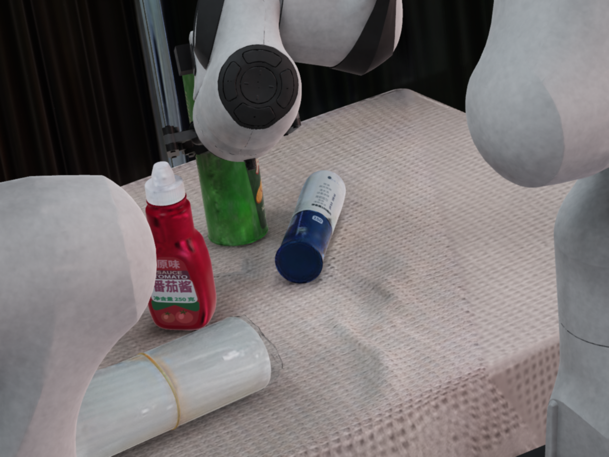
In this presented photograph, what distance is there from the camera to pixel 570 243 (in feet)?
4.134

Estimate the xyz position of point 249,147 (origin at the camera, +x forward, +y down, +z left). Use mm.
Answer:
(1556, -72, 49)

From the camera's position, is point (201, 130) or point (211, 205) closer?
point (201, 130)

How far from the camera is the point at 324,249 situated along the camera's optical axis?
1749mm

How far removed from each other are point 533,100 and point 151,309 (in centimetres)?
64.0

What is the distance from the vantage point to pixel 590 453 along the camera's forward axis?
1305 millimetres

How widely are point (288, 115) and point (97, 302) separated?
1.671 ft

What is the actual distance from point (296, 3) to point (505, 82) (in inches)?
16.47

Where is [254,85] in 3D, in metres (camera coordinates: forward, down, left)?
(1.487, -0.121, 0.043)

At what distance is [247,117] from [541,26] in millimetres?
397

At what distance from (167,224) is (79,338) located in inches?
23.73

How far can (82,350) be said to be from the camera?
1.036m

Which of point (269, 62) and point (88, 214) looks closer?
point (88, 214)

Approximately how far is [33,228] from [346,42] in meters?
0.592

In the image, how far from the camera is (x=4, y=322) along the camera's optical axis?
100.7 centimetres

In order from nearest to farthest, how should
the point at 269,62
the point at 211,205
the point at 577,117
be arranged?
the point at 577,117, the point at 269,62, the point at 211,205

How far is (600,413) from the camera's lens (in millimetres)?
1286

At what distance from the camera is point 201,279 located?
1.655 m

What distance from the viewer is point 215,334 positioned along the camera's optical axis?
1.535 metres

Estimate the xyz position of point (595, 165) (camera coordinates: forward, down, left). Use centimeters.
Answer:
(117.2, -4.2, -19.5)

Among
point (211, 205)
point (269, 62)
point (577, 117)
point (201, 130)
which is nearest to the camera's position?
point (577, 117)

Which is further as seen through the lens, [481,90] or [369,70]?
[369,70]

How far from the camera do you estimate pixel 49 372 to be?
3.373ft
